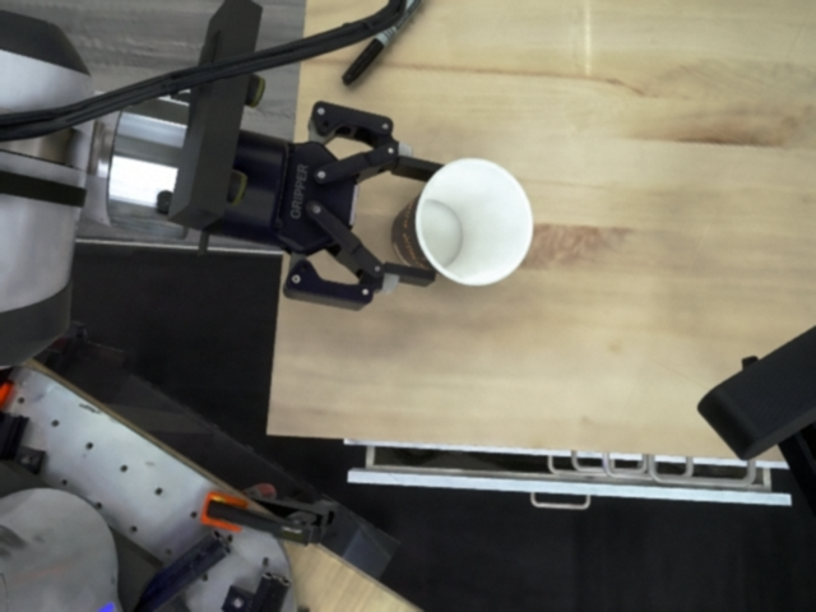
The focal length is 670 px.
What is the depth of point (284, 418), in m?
0.549
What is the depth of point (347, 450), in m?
1.399
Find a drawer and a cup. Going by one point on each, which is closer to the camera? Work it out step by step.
Drawer: pixel (677, 481), depth ≈ 65.8 cm
Cup: pixel (469, 207), depth ≈ 54.6 cm
Compare the depths: 54.6 < 65.8
Closer to the camera: cup
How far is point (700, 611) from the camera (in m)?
1.349
